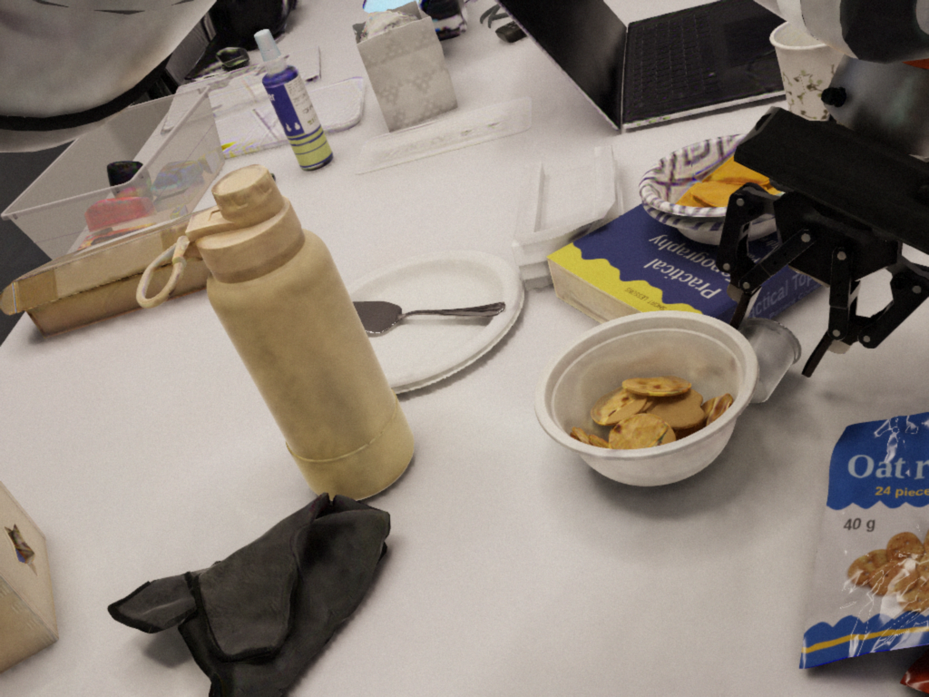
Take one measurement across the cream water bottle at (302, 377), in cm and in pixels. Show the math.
Real size ≈ 8.8 cm
Endpoints: (262, 397), (371, 345)
Size in pixels = √((371 − 262)² + (397 − 345)²) = 121 px
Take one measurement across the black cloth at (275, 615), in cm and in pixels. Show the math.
Real size ≈ 8.9 cm
Endpoints: (241, 547), (301, 667)
Size in pixels = √((301 − 241)² + (667 − 547)²) = 134 px
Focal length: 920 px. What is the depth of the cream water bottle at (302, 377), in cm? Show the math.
Distance from the camera = focal length × real size / size in pixels = 920 × 8.8 / 121 = 66.9 cm
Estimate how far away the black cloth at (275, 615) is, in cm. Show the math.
Distance from the camera = focal length × real size / size in pixels = 920 × 8.9 / 134 = 61.1 cm
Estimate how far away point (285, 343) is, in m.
0.631
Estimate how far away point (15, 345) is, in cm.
114.0
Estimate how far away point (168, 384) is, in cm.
95.3
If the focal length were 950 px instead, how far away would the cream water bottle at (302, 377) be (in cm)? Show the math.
Distance from the camera = focal length × real size / size in pixels = 950 × 8.8 / 121 = 69.1 cm
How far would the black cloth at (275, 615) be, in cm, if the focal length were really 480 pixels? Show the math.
Distance from the camera = focal length × real size / size in pixels = 480 × 8.9 / 134 = 31.9 cm
